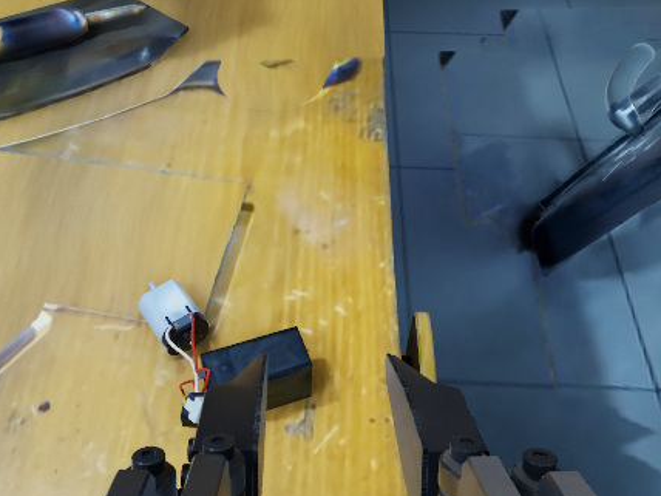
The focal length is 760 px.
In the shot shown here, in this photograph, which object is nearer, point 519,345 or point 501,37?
point 519,345

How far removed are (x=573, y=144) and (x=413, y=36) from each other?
510 mm

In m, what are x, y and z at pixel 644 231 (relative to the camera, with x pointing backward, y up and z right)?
(-1.544, 0.042, 0.615)

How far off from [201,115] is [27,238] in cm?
11.5

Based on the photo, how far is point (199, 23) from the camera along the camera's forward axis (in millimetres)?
466

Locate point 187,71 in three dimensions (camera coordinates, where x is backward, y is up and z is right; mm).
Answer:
(-435, 105, -85)

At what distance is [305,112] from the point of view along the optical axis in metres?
0.416

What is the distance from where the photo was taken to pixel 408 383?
0.187 meters

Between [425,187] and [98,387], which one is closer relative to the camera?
[98,387]

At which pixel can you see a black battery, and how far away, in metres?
(284,351), 0.294 metres

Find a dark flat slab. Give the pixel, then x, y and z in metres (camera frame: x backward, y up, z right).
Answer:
(105, 59), at (-0.433, 0.112, -0.133)

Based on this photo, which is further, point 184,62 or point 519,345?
point 519,345

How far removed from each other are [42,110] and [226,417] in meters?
0.299

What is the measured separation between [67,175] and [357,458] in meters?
0.201

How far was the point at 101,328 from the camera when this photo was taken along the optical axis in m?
0.325

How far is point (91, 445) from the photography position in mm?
293

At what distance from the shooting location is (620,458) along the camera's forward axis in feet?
4.102

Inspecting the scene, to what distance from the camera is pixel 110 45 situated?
442 millimetres

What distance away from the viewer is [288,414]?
0.305 m
